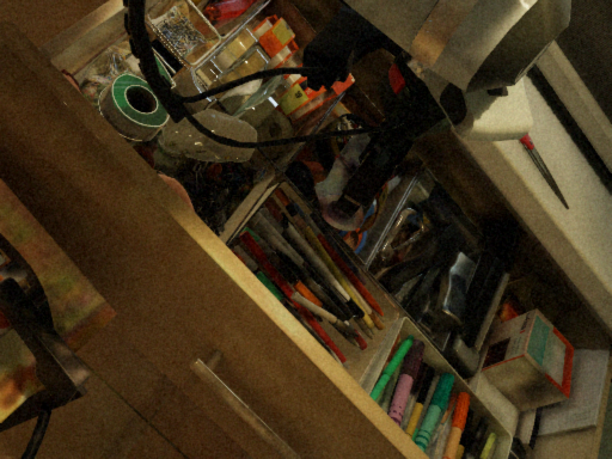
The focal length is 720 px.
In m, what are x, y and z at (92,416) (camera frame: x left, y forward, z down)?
(0.411, 1.387, 0.360)

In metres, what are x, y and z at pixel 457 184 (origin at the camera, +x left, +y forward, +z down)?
(-0.230, 1.093, -0.068)

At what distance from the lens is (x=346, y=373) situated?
0.640m

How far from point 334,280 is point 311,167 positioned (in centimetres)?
15.5

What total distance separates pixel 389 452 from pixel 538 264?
1.854 feet

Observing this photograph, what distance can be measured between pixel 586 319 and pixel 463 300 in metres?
0.262

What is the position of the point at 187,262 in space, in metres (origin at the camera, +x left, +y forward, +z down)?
(0.100, 0.607, 0.028)

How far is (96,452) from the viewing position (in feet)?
4.489

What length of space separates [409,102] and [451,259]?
460 millimetres

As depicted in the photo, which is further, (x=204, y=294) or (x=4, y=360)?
(x=204, y=294)

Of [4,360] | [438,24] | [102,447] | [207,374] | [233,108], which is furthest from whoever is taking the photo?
[102,447]

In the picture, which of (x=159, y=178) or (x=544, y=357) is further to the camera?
(x=544, y=357)

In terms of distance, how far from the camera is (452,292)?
93.7cm

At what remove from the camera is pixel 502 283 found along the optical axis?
1.002 m

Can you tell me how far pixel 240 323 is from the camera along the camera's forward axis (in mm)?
630

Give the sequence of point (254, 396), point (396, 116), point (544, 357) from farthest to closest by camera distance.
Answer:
point (544, 357)
point (254, 396)
point (396, 116)

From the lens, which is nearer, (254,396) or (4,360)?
(4,360)

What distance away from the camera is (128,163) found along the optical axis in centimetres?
56.6

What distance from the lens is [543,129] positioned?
0.949 m

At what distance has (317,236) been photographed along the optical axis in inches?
33.17

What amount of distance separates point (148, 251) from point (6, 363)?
14.3 cm

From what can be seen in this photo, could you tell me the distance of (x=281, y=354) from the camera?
634mm

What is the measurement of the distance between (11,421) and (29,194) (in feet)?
0.646
